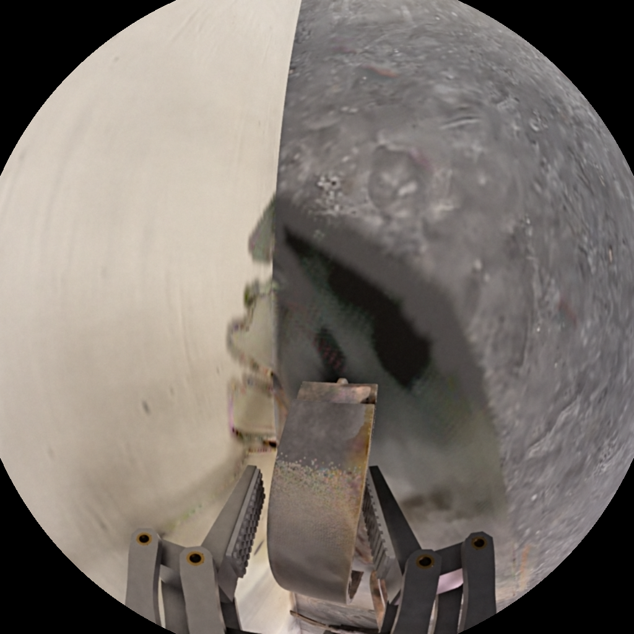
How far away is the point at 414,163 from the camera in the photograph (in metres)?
0.111

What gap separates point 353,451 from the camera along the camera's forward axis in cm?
8.4

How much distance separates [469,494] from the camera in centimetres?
10.5

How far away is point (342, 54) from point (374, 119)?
0.101m

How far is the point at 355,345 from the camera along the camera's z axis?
13.3cm

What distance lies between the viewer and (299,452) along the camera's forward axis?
3.53 inches

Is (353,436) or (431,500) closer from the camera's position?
(353,436)

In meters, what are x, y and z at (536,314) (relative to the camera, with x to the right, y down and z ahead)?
(0.118, -0.001, 0.090)

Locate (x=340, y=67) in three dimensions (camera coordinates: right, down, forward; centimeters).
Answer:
(1.9, -20.7, 12.0)

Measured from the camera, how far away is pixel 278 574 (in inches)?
2.67

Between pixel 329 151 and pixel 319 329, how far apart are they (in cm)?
11.6

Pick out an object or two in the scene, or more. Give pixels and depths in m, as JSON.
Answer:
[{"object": "brake shoe", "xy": [319, 516], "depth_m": 0.072}]

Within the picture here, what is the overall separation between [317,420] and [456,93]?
0.722ft

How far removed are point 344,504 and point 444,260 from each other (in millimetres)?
123

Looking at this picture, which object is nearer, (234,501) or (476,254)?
(234,501)

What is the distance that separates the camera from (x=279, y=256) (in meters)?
0.148

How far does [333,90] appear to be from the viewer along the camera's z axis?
0.125 m
